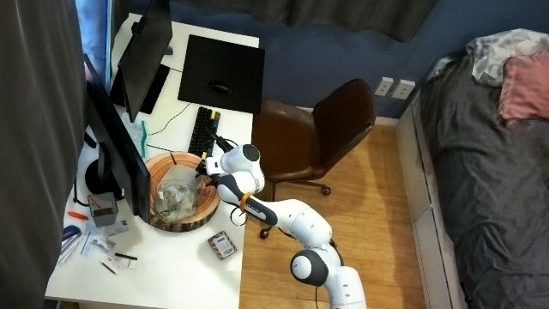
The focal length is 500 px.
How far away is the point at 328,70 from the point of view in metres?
3.090

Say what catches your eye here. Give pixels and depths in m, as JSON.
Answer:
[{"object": "black monitor", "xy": [137, 84], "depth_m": 2.080}, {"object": "beige cap", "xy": [179, 207], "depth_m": 1.913}, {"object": "brown chair", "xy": [339, 126], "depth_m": 2.640}, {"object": "black mouse", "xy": [221, 88], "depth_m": 2.403}]

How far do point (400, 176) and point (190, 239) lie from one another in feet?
6.029

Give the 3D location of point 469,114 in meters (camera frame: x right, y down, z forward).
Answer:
(1.083, -0.221, 2.782)

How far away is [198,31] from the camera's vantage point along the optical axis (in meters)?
2.631

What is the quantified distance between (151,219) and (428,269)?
171.0 cm

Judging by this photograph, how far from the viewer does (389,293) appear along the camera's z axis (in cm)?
287.2

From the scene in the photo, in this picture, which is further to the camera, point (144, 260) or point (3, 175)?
point (144, 260)

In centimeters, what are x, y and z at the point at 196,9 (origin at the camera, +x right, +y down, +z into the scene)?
(-40.0, -74.0, 255.1)

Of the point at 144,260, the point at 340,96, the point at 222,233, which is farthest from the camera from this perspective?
the point at 340,96

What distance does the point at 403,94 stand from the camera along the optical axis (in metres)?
3.248

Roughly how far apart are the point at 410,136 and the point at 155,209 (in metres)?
1.989

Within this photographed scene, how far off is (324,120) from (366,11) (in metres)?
0.610

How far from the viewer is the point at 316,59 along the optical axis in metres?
3.006

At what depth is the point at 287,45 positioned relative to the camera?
114.35 inches

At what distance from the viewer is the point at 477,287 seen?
235.3cm

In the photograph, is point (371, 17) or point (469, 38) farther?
point (469, 38)

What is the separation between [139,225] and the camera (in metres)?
1.959
